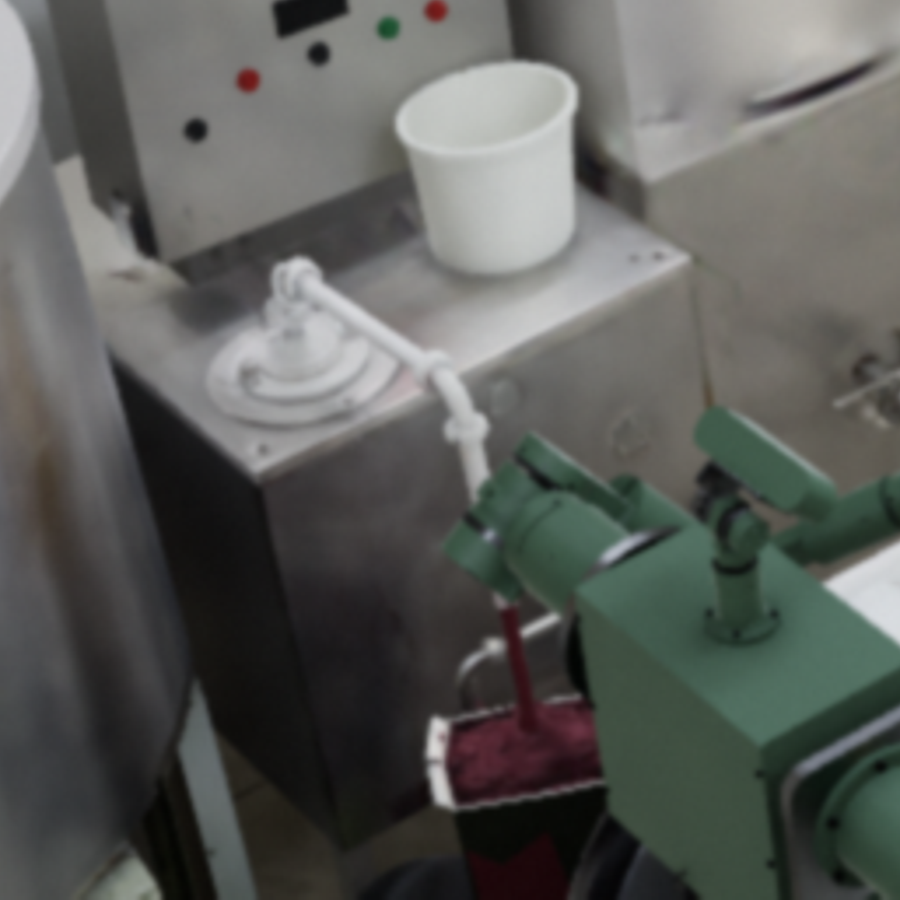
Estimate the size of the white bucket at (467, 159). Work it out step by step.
Real span ≈ 27.7 cm
Edges: (486, 63), (486, 273)
Apparent span = 273 − 63 = 210 px
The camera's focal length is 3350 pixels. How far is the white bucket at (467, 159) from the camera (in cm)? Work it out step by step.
Distance = focal length × real span / apparent span = 3350 × 27.7 / 210 = 441.9 cm
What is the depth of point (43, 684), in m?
3.760
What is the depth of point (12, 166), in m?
3.586
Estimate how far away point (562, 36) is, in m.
4.359
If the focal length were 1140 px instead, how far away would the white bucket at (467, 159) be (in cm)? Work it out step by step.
Distance = focal length × real span / apparent span = 1140 × 27.7 / 210 = 150.4 cm
